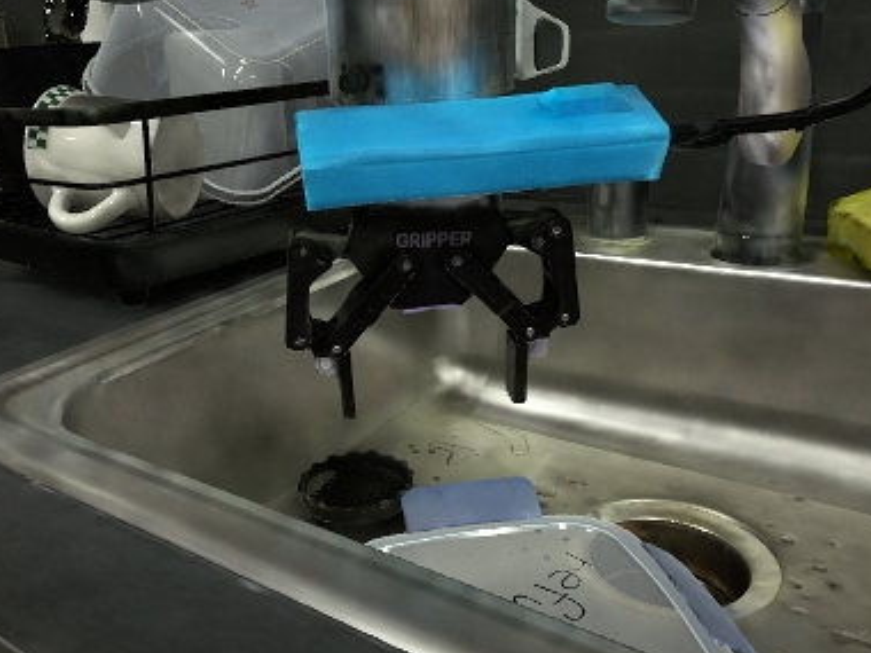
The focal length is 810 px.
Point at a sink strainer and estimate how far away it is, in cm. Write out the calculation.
Pixel: (381, 480)
Edges: (300, 493), (412, 482)
Size in pixels = √((412 − 300)² + (493 − 482)²) = 113 px
Real size ≈ 7.5 cm
Depth = focal length × real size ÷ size in pixels = 810 × 7.5 ÷ 113 = 53.8 cm
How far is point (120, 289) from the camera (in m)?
0.50
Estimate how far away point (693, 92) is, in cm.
64.0
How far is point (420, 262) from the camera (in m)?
0.40
